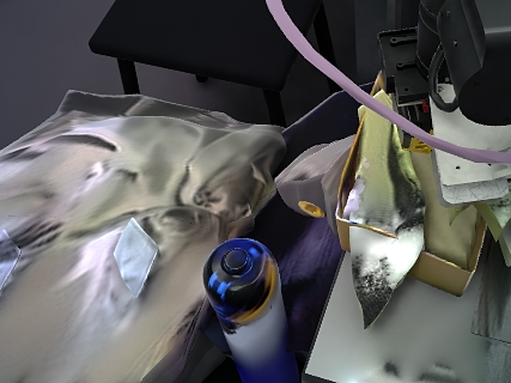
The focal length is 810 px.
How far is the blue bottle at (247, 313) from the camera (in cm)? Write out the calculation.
Actual span ~ 6.9 cm
Edge pixels: (219, 319), (284, 307)
Span in pixels = sqrt((284 - 219)**2 + (319 - 307)**2) = 66 px
Depth = focal length * actual span / span in pixels = 810 * 6.9 / 66 = 84.7 cm
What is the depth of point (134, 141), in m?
0.966
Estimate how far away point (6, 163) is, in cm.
100.7
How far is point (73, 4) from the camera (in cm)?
198.1
